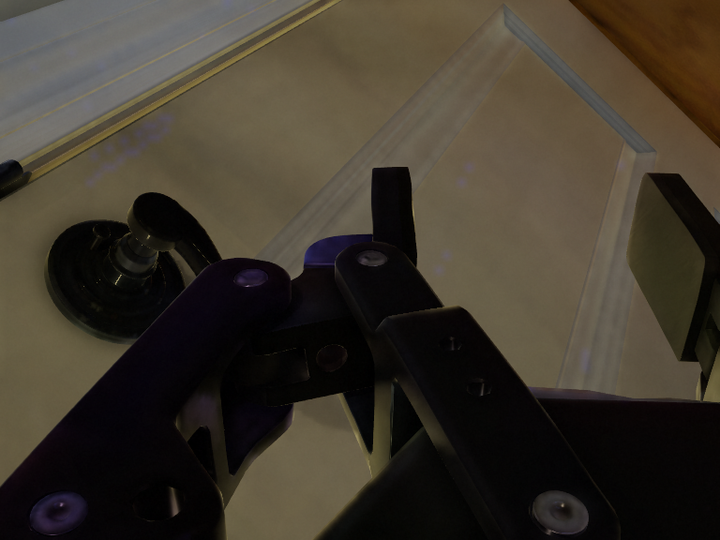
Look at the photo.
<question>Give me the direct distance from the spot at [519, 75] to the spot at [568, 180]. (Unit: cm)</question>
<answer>Around 14.5 centimetres.</answer>
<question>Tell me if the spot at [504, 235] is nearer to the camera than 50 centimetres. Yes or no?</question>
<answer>No.</answer>
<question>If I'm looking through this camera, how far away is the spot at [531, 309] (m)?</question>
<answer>Around 0.562 metres.</answer>
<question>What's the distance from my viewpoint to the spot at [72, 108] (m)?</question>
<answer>Around 0.400 metres.</answer>
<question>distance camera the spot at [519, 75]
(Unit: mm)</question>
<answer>Around 810 millimetres.</answer>
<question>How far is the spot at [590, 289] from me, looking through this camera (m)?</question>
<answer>Around 0.643 metres.</answer>
